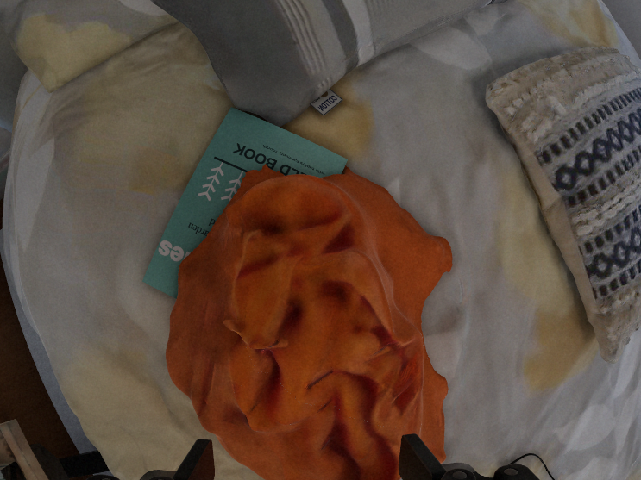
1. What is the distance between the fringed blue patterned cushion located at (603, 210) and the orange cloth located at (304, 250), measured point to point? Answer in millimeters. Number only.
433
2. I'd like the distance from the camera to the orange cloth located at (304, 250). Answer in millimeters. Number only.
266
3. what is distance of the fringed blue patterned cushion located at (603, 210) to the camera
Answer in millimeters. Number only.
354
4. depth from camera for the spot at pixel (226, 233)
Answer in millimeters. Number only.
324
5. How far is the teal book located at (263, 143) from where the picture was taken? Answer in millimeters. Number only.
383
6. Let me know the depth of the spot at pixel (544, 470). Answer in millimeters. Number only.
388
